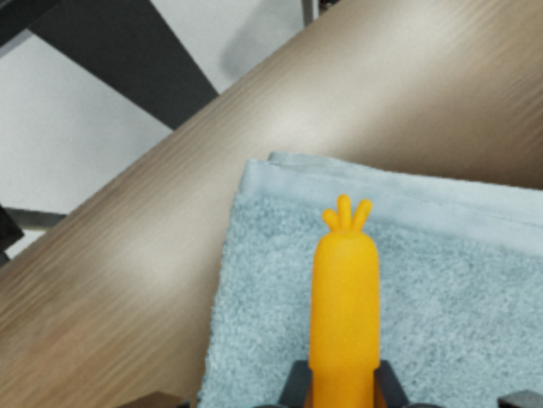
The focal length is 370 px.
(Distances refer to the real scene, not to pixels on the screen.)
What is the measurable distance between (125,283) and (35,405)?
0.07m

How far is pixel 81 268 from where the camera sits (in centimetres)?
19.3

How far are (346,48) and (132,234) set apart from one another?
0.455 feet

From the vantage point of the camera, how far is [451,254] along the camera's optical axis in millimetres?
147

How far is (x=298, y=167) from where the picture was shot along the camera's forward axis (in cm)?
15.6

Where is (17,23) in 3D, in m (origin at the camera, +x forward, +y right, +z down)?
(0.185, -0.108, -0.080)

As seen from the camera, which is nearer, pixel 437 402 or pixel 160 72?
pixel 437 402

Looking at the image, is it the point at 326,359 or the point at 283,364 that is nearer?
the point at 326,359

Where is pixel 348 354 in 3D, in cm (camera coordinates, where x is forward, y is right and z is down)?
(10.4, 2.3, 4.2)

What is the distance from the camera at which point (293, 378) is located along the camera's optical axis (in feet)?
0.34

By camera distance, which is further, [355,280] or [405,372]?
[405,372]

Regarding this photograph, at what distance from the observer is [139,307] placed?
18.7 cm

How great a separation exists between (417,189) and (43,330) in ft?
0.59

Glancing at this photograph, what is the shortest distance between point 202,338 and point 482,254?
131mm

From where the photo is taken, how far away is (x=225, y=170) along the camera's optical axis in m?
0.19

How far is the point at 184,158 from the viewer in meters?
0.19

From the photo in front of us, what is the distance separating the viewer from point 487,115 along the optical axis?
0.17m
